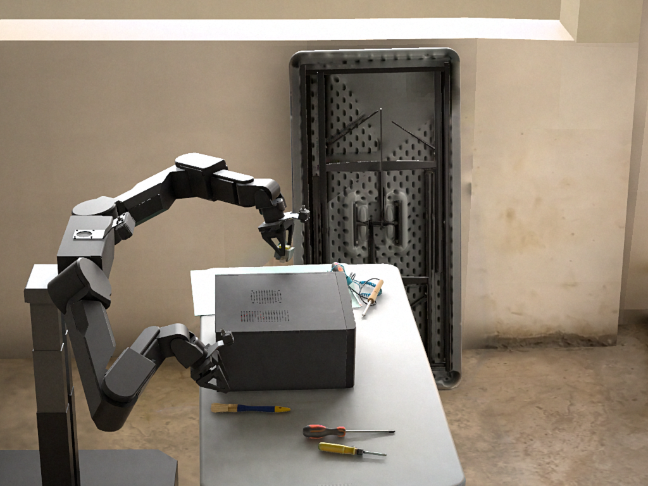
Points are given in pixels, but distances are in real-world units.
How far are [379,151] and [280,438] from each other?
1753 mm

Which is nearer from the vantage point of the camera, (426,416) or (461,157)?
(426,416)

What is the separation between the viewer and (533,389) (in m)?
5.056

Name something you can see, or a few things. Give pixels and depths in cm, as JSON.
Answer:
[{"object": "brush", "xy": [227, 407], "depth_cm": 348.4}, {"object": "yellow screwdriver", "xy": [357, 451], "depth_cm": 330.6}]

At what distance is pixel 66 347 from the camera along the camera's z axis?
3.737m

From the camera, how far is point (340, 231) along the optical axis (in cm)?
494.9

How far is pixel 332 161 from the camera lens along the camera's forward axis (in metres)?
4.907

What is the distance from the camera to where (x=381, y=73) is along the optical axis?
4.846m

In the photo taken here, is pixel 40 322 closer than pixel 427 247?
Yes

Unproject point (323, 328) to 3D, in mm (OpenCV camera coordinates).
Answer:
(-2, 216, 3536)

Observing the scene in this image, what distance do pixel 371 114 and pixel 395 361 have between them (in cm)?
137.2

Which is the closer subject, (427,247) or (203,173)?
(203,173)

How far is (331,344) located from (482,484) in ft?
3.884

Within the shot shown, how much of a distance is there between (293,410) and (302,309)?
0.282 meters

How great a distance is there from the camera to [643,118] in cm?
517.6

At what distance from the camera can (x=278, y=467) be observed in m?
3.262

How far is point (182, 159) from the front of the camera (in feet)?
13.095

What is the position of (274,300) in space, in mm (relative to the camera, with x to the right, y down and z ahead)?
(-129, 151, 3677)
